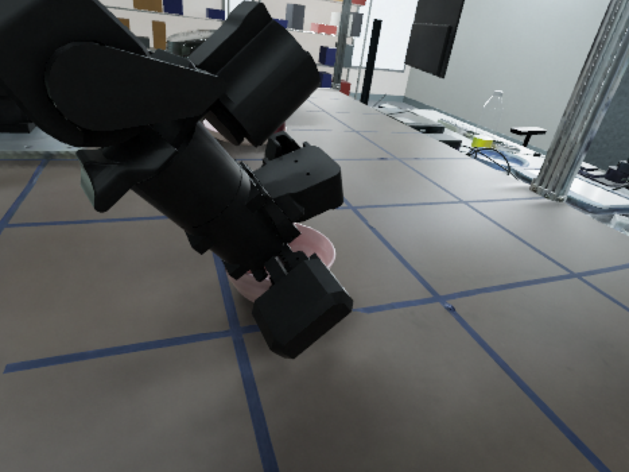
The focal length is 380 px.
[INFO] sensor-to-pixel (276, 111) distance: 9 inches.
[INFO] extra depth of pixel (383, 301) over pixel (284, 61): 9 inches.
[INFO] distance pixel (455, 336) to pixel (7, 58): 16 inches.
[INFO] pixel (7, 58) camera distance: 6 inches.
[INFO] measured depth of pixel (437, 375): 14 inches.
